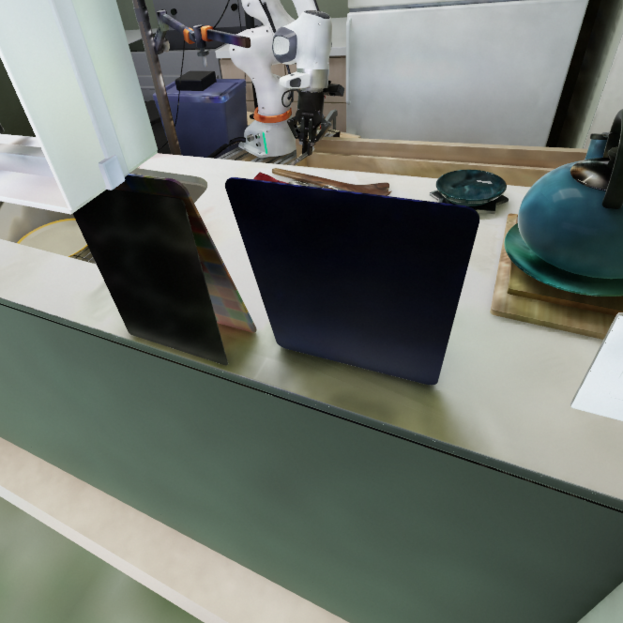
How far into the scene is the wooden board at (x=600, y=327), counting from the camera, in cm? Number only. 67.0
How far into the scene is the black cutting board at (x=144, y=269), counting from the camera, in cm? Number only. 57.5
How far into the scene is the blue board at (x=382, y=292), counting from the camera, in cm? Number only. 49.0
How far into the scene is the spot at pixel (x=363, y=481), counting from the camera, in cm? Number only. 70.0
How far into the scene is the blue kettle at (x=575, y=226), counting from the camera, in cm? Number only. 65.1
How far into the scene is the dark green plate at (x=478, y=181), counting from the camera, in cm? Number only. 97.6
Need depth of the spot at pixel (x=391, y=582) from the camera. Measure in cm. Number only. 91.2
